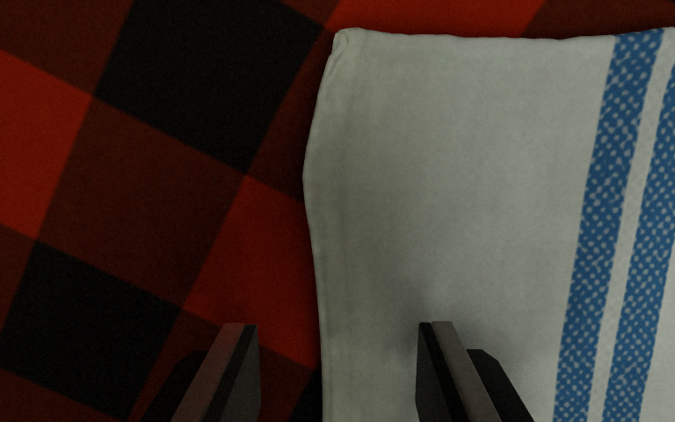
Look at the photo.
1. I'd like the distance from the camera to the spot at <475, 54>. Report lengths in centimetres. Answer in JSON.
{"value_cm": 10}
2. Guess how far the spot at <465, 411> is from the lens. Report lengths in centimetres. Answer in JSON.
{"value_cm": 7}
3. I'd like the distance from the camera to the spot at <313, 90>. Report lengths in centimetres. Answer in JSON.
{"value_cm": 10}
